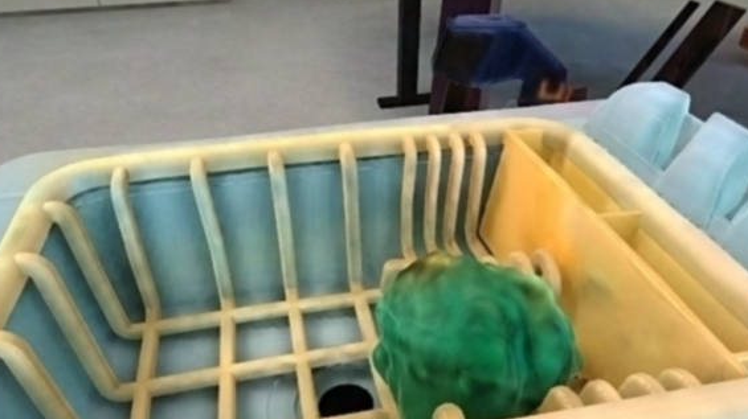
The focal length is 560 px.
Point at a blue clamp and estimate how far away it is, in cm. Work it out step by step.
Pixel: (493, 38)
Endpoints: (430, 67), (554, 56)
Apparent size = sqrt((554 - 430)**2 + (67 - 56)**2) = 124 px
Actual size ~ 8.4 cm
Distance from the camera = focal length * actual size / apparent size = 560 * 8.4 / 124 = 37.9 cm
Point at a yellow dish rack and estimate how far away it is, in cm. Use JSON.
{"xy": [673, 325], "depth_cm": 12.8}
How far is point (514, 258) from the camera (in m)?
0.164
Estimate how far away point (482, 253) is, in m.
0.204
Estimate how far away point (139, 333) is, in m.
0.196
